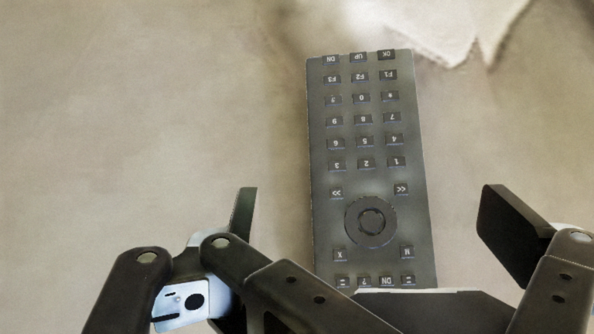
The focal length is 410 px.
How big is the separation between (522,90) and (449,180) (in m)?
0.079

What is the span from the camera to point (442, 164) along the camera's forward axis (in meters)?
0.237

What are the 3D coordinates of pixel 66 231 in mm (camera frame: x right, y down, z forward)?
(-121, 34, 216)

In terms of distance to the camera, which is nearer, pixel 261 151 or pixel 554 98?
pixel 261 151

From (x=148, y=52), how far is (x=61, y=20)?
0.207 ft

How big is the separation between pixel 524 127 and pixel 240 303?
0.210 meters

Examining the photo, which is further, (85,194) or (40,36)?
(40,36)

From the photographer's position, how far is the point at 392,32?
26.5cm

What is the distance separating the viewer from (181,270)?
0.362 feet

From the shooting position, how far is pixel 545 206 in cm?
23.4

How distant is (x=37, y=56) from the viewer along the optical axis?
9.87 inches

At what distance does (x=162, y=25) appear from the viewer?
10.24 inches

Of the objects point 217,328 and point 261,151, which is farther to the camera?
point 261,151

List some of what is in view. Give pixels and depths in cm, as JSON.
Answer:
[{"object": "black remote", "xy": [379, 173], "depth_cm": 19.4}]

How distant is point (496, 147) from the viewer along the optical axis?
0.243 m

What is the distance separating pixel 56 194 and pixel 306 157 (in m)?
0.137

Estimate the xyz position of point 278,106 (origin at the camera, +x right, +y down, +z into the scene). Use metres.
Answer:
(-0.011, -0.036, 0.243)

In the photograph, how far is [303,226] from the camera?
22.2 cm
